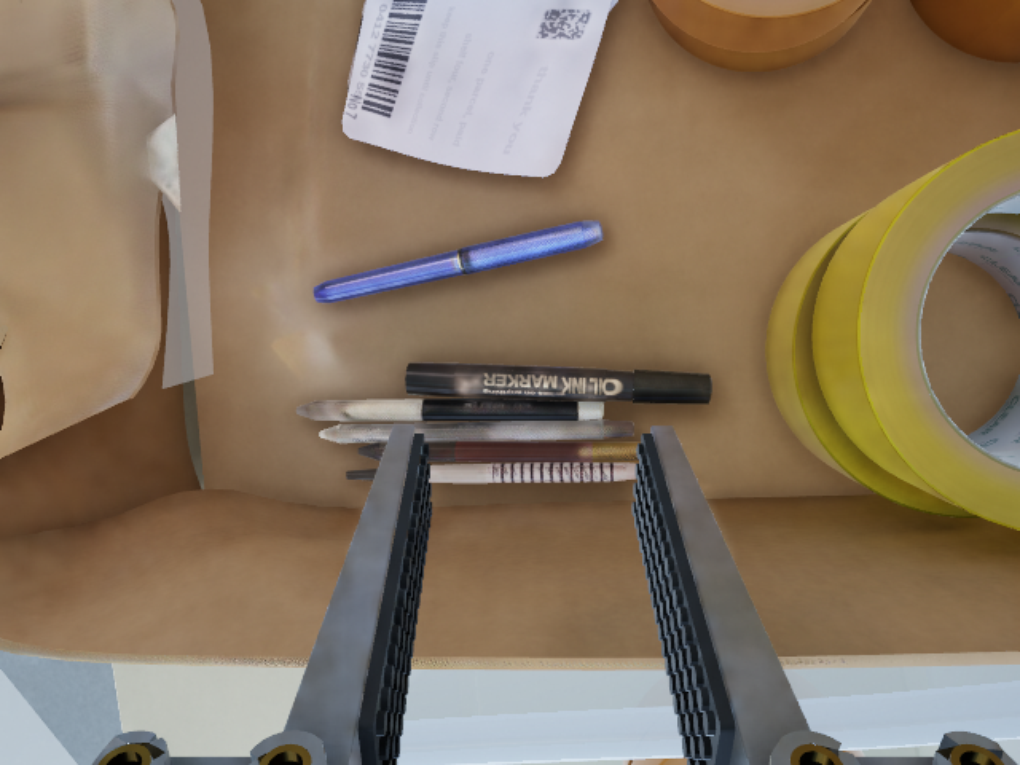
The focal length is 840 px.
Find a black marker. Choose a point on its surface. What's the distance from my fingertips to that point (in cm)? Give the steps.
Where the fingertips would meet: at (532, 472), depth: about 17.6 cm
Black marker: at (518, 380), depth: about 36.6 cm
Ahead = object depth - fingertip depth = 36.6 - 17.6 = 19.0 cm
Right of the fingertips: about -0.1 cm
Down from the fingertips: about -2.0 cm
Distance = sqrt(ahead^2 + right^2 + down^2) = sqrt(19.0^2 + (-0.1)^2 + (-2.0)^2) = 19.1 cm
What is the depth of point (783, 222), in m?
0.366
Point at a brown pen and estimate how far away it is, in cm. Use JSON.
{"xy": [443, 455], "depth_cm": 37.8}
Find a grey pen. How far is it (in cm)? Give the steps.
Location: (506, 429)
Edge pixels: (319, 434), (634, 428)
Size in pixels = sqrt((634 - 319)^2 + (434 - 428)^2) = 315 px
Actual size: about 14.3 cm
Depth = focal length * actual size / size in pixels = 840 * 14.3 / 315 = 38.1 cm
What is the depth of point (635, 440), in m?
0.377
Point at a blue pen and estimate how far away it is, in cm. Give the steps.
Location: (491, 258)
Edge pixels: (314, 295), (584, 234)
Size in pixels = sqrt((584 - 314)^2 + (295 - 234)^2) = 277 px
Actual size: about 12.5 cm
Depth = focal length * actual size / size in pixels = 840 * 12.5 / 277 = 37.9 cm
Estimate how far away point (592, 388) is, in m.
0.362
